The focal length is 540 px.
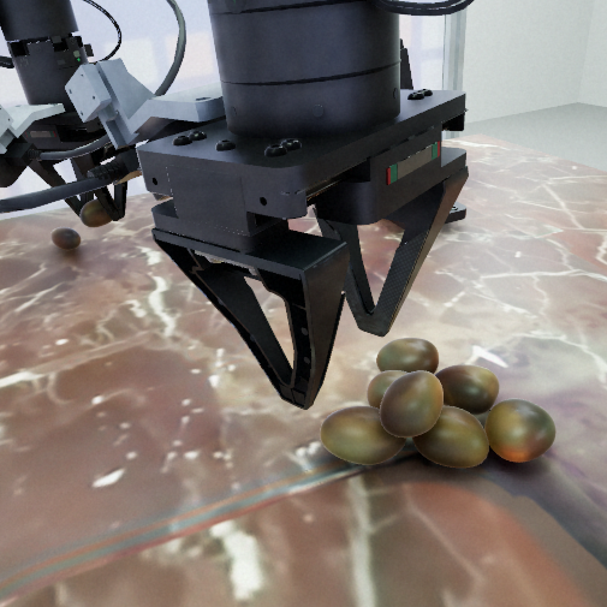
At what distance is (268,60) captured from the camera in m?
0.14

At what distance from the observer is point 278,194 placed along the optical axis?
0.13 meters

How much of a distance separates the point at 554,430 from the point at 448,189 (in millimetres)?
147

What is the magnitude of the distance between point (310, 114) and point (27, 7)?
1.209ft

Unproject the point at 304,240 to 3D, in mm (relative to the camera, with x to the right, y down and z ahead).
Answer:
(0, -18, 156)

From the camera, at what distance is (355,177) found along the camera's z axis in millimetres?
156

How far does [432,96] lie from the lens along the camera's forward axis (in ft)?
0.62

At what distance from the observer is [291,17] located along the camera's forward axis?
139mm

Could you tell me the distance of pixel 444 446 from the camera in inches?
10.43

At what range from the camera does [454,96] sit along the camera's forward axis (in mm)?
185

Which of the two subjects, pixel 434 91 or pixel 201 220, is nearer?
pixel 201 220

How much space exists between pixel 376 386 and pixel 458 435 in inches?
2.13

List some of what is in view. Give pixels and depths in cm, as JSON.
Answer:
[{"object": "brown rounded fruit", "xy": [363, 428], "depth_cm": 27.4}]

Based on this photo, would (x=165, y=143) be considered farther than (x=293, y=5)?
Yes

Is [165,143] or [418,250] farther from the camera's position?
[418,250]

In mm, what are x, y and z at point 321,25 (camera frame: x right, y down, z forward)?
(5, -72, 140)

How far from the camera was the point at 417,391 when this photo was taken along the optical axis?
0.27m
